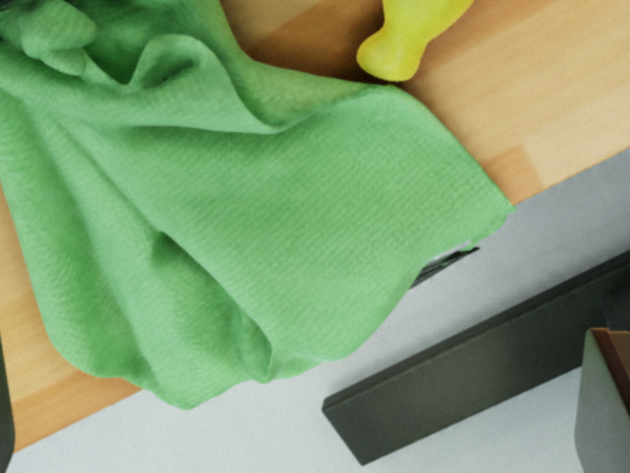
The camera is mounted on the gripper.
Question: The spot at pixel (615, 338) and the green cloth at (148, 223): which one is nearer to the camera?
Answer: spot at pixel (615, 338)

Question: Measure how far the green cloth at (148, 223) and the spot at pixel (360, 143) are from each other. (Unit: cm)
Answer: 6.2

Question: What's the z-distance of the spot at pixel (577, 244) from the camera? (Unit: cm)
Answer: 92.8

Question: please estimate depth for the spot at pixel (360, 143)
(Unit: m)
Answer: 0.301

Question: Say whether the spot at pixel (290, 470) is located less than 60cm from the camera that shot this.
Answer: No

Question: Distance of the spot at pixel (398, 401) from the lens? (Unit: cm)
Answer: 97.6

